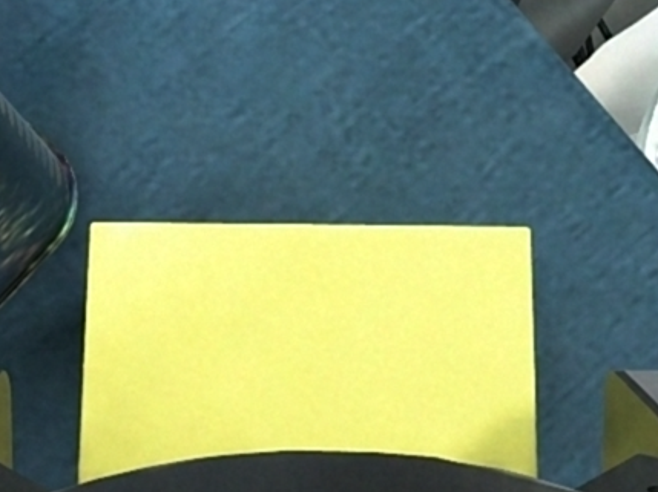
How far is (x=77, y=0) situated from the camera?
271 millimetres

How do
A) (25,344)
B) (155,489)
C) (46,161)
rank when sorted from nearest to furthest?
(155,489), (46,161), (25,344)

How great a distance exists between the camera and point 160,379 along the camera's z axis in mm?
189

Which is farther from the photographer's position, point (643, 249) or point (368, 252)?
point (643, 249)

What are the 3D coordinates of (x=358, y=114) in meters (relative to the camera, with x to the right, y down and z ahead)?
(0.006, -0.029, 0.268)

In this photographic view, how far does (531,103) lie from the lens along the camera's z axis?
270mm

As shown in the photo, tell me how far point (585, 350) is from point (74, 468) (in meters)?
0.110

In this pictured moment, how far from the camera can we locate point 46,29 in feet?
0.884

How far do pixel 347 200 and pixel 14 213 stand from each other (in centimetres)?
7.4

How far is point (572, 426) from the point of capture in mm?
259

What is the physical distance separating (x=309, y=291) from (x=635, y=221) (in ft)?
0.336

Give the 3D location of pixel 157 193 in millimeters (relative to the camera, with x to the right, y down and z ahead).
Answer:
(-37, -11, 264)

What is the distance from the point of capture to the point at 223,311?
191mm

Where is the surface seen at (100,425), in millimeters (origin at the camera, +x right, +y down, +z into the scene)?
(-35, 27, 188)

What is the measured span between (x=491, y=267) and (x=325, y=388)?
0.105ft

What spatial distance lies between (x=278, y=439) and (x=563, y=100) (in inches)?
4.66

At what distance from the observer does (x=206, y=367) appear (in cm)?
19.0

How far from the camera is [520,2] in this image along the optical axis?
0.653 metres

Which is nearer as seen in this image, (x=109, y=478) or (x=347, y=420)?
(x=109, y=478)

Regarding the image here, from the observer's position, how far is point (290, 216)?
26.4 cm

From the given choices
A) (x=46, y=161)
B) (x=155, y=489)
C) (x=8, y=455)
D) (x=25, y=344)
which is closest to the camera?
(x=155, y=489)

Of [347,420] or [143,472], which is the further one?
[347,420]
